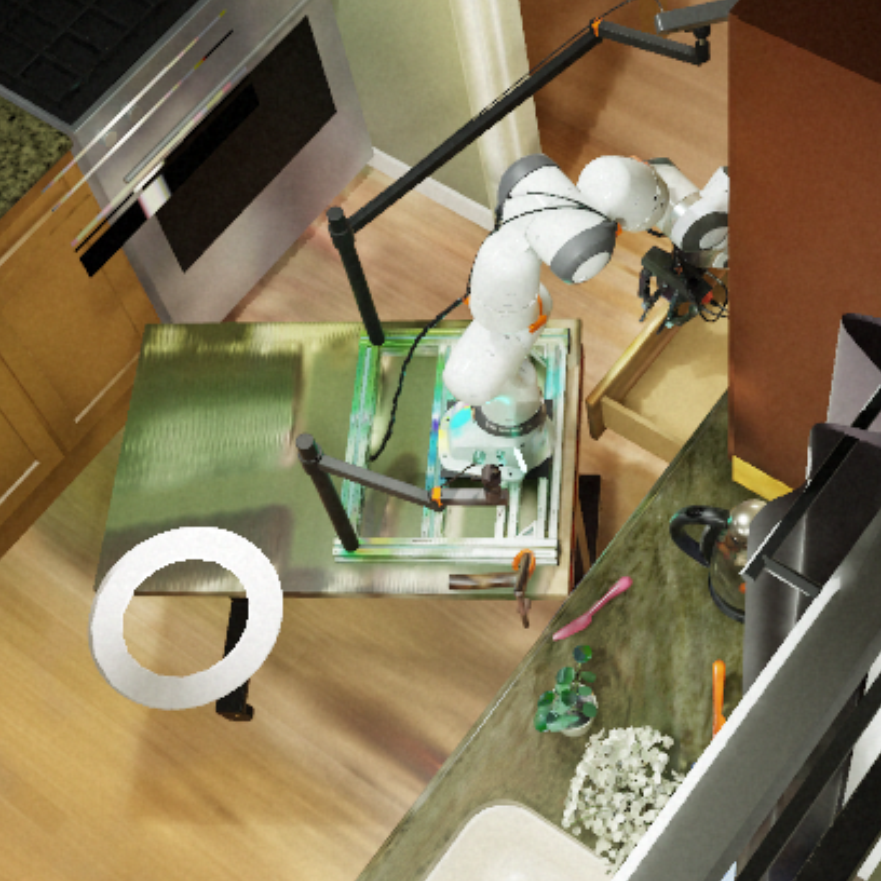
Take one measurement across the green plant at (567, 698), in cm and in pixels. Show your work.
Real span ≈ 10.5 cm
Opposite edges: (562, 731), (572, 667)
Span in the image = sqrt((572 - 562)^2 + (731 - 667)^2) = 65 px
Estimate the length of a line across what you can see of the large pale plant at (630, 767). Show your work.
Real span ≈ 18.4 cm
Opposite edges: (587, 827), (658, 730)
Span in the image = sqrt((658 - 587)^2 + (827 - 730)^2) = 120 px
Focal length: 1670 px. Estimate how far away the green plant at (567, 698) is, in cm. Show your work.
Depth = focal length * real span / span in the image = 1670 * 10.5 / 65 = 269.8 cm
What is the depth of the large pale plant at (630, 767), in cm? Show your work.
Depth = focal length * real span / span in the image = 1670 * 18.4 / 120 = 256.1 cm
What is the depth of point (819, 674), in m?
1.290
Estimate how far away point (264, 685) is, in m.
3.875
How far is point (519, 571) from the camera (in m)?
3.012
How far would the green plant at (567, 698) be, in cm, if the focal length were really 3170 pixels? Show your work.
Depth = focal length * real span / span in the image = 3170 * 10.5 / 65 = 512.1 cm
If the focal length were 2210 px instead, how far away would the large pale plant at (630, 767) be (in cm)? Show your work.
Depth = focal length * real span / span in the image = 2210 * 18.4 / 120 = 338.9 cm
